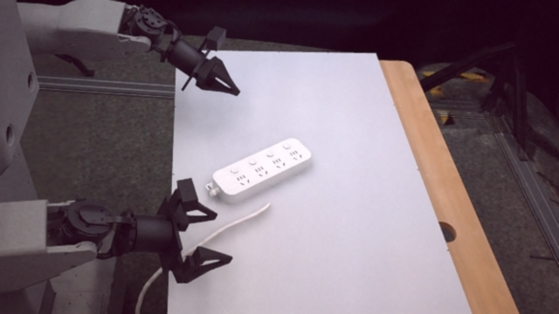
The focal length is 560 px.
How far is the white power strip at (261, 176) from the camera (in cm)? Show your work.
Physical size ≈ 7.4 cm
Endpoints: (250, 155), (267, 188)
Size in the image = √((267 − 250)² + (188 − 155)²) = 37 px
Depth = focal length × physical size / size in the image = 560 × 7.4 / 37 = 112.0 cm
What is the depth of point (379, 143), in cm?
120.5
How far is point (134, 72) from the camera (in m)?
2.309
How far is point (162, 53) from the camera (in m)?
1.139
